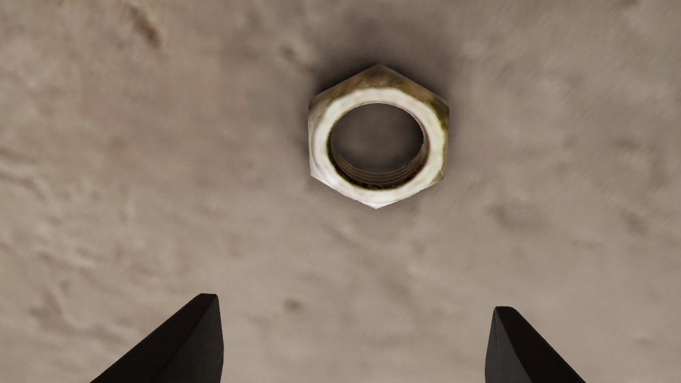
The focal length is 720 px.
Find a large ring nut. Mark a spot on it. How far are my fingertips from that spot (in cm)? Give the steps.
Where the fingertips would meet: pixel (354, 328), depth ≈ 11.7 cm
Large ring nut: pixel (347, 179), depth ≈ 18.6 cm
Ahead = object depth − fingertip depth = 18.6 − 11.7 = 6.9 cm
Right of the fingertips ≈ 0.0 cm
Down from the fingertips ≈ -2.6 cm
Straight-line distance = √(ahead² + right² + down²) = √(6.9² + 0.0² + (-2.6)²) = 7.4 cm
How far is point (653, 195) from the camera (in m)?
0.194
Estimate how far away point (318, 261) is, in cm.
21.5
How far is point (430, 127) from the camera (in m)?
0.177
